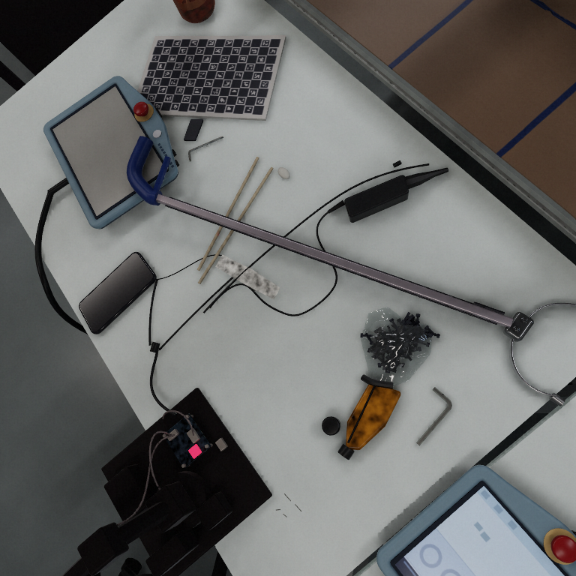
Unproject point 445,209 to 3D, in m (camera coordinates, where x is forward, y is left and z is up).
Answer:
(0.751, -0.264, 0.132)

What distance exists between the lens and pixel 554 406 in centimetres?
95.5

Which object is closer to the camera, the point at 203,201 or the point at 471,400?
the point at 471,400

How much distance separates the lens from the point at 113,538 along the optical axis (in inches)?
21.80

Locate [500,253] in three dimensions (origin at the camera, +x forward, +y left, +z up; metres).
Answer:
(0.714, -0.340, 0.056)

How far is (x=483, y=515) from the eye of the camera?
1.951ft

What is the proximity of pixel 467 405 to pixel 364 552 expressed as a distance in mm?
260

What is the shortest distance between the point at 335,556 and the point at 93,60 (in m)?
1.100

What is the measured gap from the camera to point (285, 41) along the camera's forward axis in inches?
35.92

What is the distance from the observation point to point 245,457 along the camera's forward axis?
2.309 feet

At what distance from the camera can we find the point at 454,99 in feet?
2.344

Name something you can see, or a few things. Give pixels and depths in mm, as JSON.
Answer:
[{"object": "long thin bar", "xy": [143, 190], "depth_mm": 811}, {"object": "power brick", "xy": [385, 191], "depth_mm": 750}, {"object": "chequered board", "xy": [211, 70], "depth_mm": 925}, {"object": "hex key", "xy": [435, 390], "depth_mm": 674}, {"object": "phone", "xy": [96, 303], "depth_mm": 831}]

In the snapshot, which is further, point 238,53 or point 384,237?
point 238,53

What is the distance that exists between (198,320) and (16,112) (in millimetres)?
686

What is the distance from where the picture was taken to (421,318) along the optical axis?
712mm

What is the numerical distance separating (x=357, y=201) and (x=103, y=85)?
1.972 feet

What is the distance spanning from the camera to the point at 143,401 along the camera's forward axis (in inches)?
30.35

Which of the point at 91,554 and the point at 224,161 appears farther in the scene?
the point at 224,161
